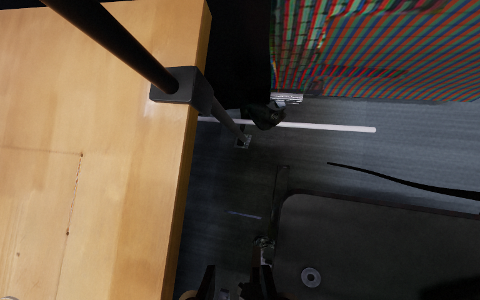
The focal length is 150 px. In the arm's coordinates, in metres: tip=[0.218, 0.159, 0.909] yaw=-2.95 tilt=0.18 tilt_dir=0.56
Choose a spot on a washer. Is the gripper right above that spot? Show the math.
Washer: pixel (316, 282)
Spot straight below the gripper: (261, 176)
Offset right in the picture ≈ 0.075 m
Offset up in the picture ≈ -0.023 m
Picture right, in the arm's axes = (cos(yaw), sin(yaw)) = (cos(-2.95), sin(-2.95)) = (-0.982, -0.190)
Picture up, in the arm's axes = (-sin(yaw), cos(yaw)) = (0.190, -0.982)
Move = offset right · picture right + offset up · picture up = 0.075 · (-0.982, -0.190) + (-0.023) · (0.190, -0.982) = (-0.078, 0.008) m
New position = tip + move = (0.218, 0.159) + (-0.078, 0.008) = (0.140, 0.167) m
Length of the move = √((-0.078)² + 0.008²) = 0.078 m
Lined up (within 0.02 m)? 0.078 ≥ 0.02, so no
